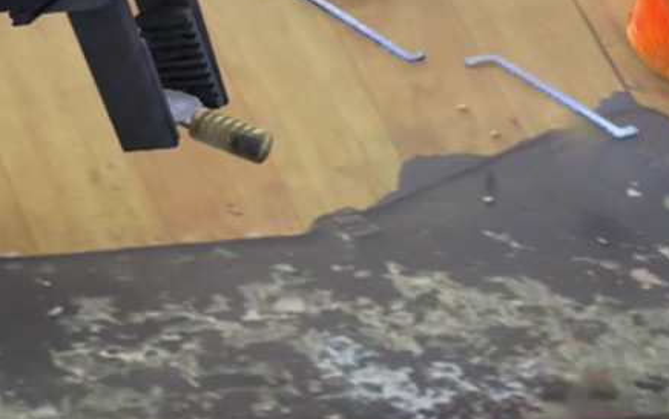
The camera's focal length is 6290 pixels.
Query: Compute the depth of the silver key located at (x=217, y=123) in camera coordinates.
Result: About 2.23 metres
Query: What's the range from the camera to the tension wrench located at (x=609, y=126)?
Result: About 2.42 metres
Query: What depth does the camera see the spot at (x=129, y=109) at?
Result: About 2.23 metres
